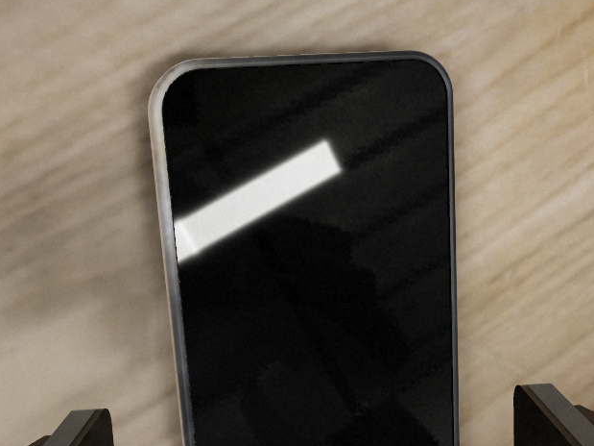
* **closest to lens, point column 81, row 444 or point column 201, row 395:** point column 81, row 444
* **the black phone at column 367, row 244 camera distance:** 18 centimetres
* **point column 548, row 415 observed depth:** 12 centimetres
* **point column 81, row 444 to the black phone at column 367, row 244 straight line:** 9 centimetres
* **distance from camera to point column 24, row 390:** 17 centimetres
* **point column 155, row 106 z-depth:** 16 centimetres
